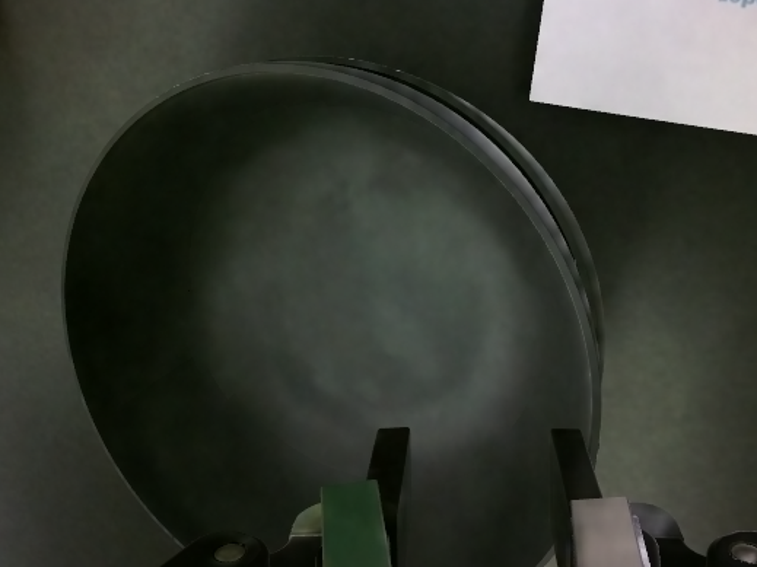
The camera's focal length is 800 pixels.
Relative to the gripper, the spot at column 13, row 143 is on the left.
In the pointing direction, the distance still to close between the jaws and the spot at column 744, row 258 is 9.6 cm.
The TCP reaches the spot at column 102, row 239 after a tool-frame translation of 11.9 cm to the left, 3.4 cm up and 8.6 cm forward.
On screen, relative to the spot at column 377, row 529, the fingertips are higher.
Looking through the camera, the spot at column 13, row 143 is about 34.9 cm away.
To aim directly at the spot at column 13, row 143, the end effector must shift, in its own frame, up.
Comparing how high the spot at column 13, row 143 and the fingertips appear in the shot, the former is higher.
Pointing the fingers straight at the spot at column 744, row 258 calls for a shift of 9.1 cm to the right and 2.5 cm up.
